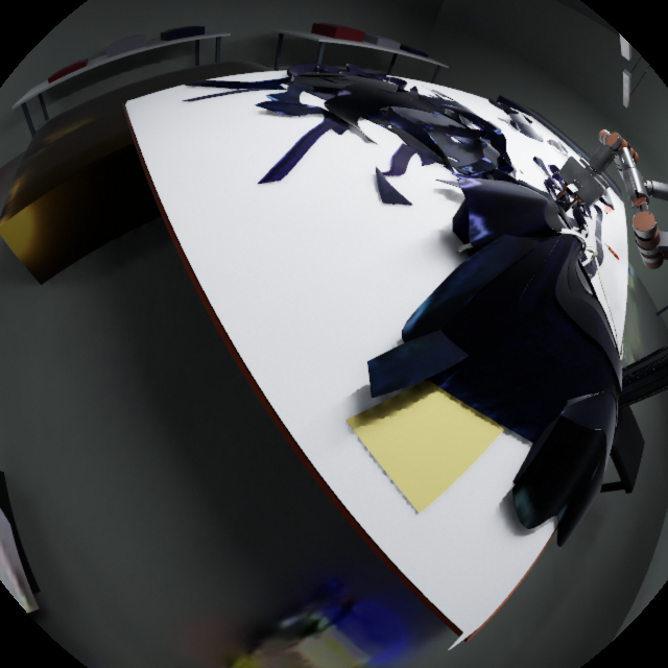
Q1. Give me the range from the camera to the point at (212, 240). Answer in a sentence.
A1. The z-distance from the camera to the point at (212, 240) is 336 millimetres.

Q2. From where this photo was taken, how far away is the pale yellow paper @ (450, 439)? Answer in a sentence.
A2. The distance between the lens and the pale yellow paper @ (450, 439) is 279 millimetres.

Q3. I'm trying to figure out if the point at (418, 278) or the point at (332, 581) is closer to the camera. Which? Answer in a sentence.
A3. Between the point at (332, 581) and the point at (418, 278), the nearer to the camera turns out to be the point at (418, 278).

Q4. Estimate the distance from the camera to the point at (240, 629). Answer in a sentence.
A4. The scene depth at the point at (240, 629) is 582 millimetres.

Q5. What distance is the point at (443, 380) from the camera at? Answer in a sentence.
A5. By my estimate, the point at (443, 380) is 302 millimetres from the camera.

